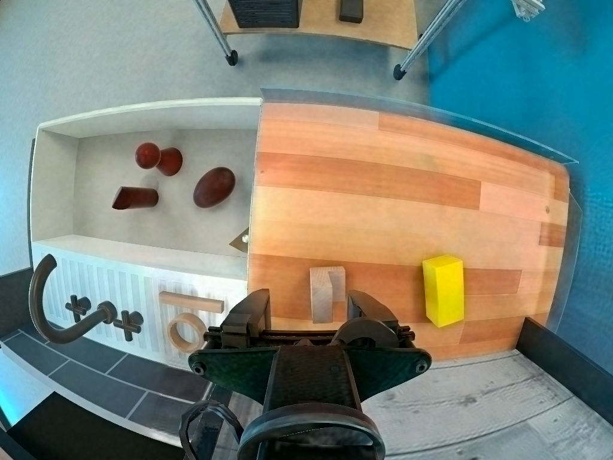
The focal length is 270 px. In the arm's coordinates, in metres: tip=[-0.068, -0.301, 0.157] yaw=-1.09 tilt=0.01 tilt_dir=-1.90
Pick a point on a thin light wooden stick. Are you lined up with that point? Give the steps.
Thin light wooden stick: at (193, 301)
Where the gripper would land: (308, 275)
Gap right in the image ≈ -0.109 m
Gap up in the image ≈ -0.025 m
Image right, in the arm's axes = (cos(yaw), sin(yaw)) = (cos(-1.09), sin(-1.09)) = (0.462, -0.887)
Image up, in the arm's axes = (-sin(yaw), cos(yaw)) = (0.887, 0.462)
Move = gap right · image right + gap up · image up = -0.109 · (0.462, -0.887) + (-0.025) · (0.887, 0.462) = (-0.073, 0.085) m
Goal = tip + move = (-0.068, -0.301) + (-0.073, 0.085) = (-0.141, -0.216) m
Length of the move = √((-0.073)² + 0.085²) = 0.112 m
Lined up (within 0.02 m)? 0.112 ≥ 0.02, so no
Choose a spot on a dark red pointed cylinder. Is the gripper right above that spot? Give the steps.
Dark red pointed cylinder: at (146, 199)
Where the gripper would land: (308, 275)
Gap right in the image ≈ -0.200 m
Gap up in the image ≈ 0.074 m
Image right, in the arm's axes = (cos(yaw), sin(yaw)) = (cos(-1.09), sin(-1.09)) = (0.462, -0.887)
Image up, in the arm's axes = (-sin(yaw), cos(yaw)) = (0.887, 0.462)
Move = gap right · image right + gap up · image up = -0.200 · (0.462, -0.887) + 0.074 · (0.887, 0.462) = (-0.027, 0.212) m
Goal = tip + move = (-0.068, -0.301) + (-0.027, 0.212) = (-0.095, -0.089) m
Length of the move = √((-0.027)² + 0.212²) = 0.214 m
Lined up (within 0.02 m)? 0.214 ≥ 0.02, so no
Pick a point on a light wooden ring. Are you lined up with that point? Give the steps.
Light wooden ring: at (183, 318)
Where the gripper would land: (308, 275)
Gap right in the image ≈ -0.119 m
Gap up in the image ≈ -0.042 m
Image right, in the arm's axes = (cos(yaw), sin(yaw)) = (cos(-1.09), sin(-1.09)) = (0.462, -0.887)
Image up, in the arm's axes = (-sin(yaw), cos(yaw)) = (0.887, 0.462)
Move = gap right · image right + gap up · image up = -0.119 · (0.462, -0.887) + (-0.042) · (0.887, 0.462) = (-0.092, 0.086) m
Goal = tip + move = (-0.068, -0.301) + (-0.092, 0.086) = (-0.160, -0.215) m
Length of the move = √((-0.092)² + 0.086²) = 0.126 m
Lined up (within 0.02 m)? 0.126 ≥ 0.02, so no
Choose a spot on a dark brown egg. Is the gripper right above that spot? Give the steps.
Dark brown egg: at (213, 179)
Where the gripper would land: (308, 275)
Gap right in the image ≈ -0.104 m
Gap up in the image ≈ 0.091 m
Image right, in the arm's axes = (cos(yaw), sin(yaw)) = (cos(-1.09), sin(-1.09)) = (0.462, -0.887)
Image up, in the arm's axes = (-sin(yaw), cos(yaw)) = (0.887, 0.462)
Move = gap right · image right + gap up · image up = -0.104 · (0.462, -0.887) + 0.091 · (0.887, 0.462) = (0.033, 0.134) m
Goal = tip + move = (-0.068, -0.301) + (0.033, 0.134) = (-0.035, -0.167) m
Length of the move = √(0.033² + 0.134²) = 0.138 m
Lined up (within 0.02 m)? 0.138 ≥ 0.02, so no
